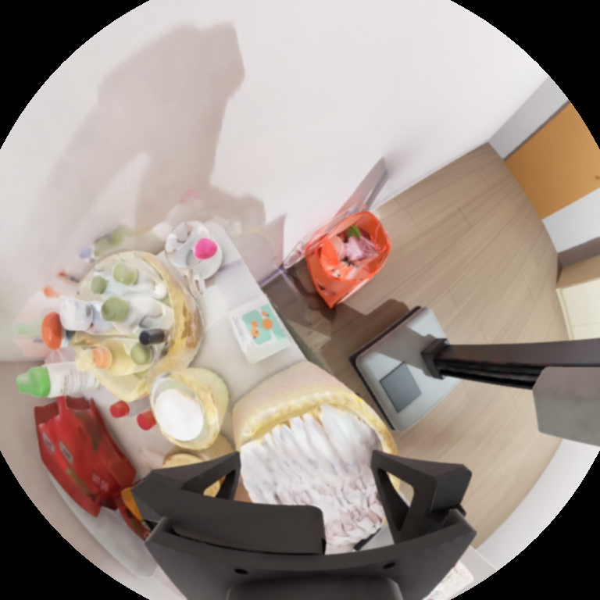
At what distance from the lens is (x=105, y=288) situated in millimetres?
201

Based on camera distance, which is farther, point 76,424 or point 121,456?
point 121,456

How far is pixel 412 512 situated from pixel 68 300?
34.5 cm

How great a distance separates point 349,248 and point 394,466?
969mm

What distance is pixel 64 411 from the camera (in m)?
0.204

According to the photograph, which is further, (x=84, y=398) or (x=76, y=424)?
(x=84, y=398)

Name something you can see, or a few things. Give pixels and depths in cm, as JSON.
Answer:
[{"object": "orange bag", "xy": [328, 280], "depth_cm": 97.9}, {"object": "white rectangular packet", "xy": [258, 345], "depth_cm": 26.9}, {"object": "red snack bag", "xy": [76, 429], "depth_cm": 20.4}]

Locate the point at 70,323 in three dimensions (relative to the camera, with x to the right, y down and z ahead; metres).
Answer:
(-0.253, 0.026, 0.165)

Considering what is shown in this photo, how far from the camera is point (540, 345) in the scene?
400 millimetres

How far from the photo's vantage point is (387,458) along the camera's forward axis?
4.04 inches

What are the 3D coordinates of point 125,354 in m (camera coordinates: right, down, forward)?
(-0.224, 0.070, 0.232)

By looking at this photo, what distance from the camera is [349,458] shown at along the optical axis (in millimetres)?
184

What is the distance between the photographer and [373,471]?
11.9 cm

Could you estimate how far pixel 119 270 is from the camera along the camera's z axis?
20.4 cm

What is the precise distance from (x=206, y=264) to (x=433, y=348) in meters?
0.990

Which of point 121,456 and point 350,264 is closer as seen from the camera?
point 121,456

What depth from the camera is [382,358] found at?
95.0 centimetres

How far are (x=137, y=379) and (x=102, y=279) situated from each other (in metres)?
0.176
